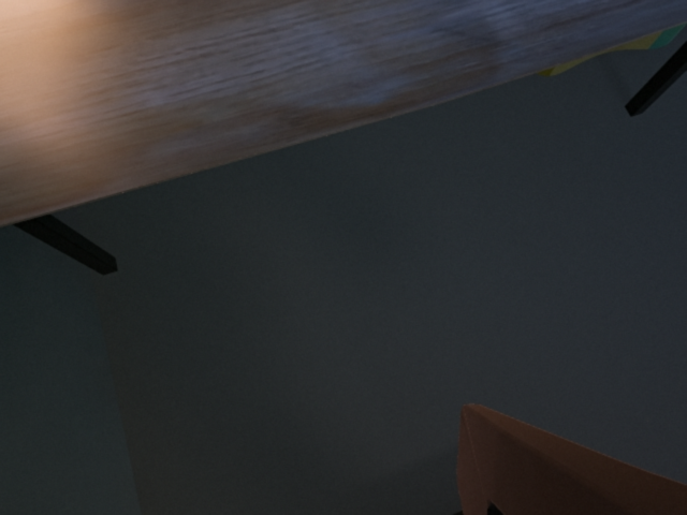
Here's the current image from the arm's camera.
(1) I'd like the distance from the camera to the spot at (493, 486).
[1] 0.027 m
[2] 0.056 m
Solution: 2
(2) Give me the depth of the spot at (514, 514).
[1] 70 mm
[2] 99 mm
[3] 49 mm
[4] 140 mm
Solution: 3
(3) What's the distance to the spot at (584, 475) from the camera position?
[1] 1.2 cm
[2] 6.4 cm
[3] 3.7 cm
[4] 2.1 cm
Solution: 3
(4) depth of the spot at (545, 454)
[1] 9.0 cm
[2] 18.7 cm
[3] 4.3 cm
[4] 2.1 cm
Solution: 3
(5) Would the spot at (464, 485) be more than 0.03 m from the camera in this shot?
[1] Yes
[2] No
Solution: 1
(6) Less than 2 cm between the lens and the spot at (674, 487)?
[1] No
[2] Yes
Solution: 1
